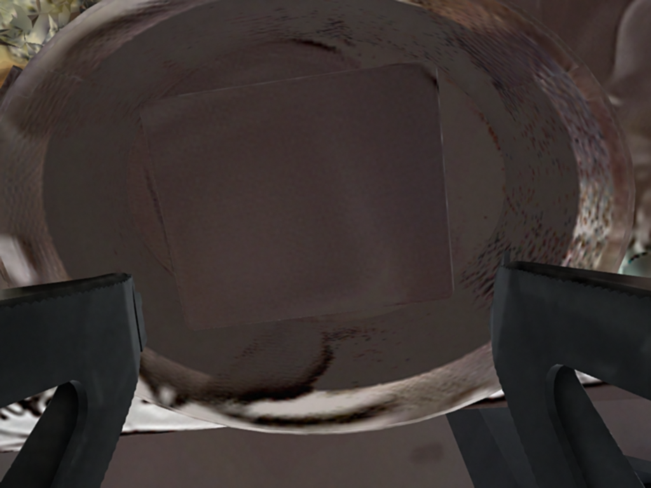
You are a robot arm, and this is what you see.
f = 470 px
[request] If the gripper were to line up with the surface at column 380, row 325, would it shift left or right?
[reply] It's right for the surface at column 380, row 325.
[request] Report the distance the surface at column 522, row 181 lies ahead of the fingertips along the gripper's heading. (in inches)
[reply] Approximately 5.3 inches.
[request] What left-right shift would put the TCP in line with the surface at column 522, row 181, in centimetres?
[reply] Probably 8.6 centimetres right.
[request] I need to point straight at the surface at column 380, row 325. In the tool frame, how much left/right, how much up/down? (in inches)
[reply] Go 1.1 inches right and 3.4 inches down.
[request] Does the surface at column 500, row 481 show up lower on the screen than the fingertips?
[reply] Yes.
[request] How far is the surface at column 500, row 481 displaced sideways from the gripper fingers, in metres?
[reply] 0.139 metres right, more or less.
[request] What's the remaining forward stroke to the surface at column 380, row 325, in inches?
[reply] 5.1 inches more.
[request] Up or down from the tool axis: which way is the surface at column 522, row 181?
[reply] Move the gripper down.
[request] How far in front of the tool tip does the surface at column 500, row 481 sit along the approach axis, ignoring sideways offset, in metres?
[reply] 0.209 metres ahead.
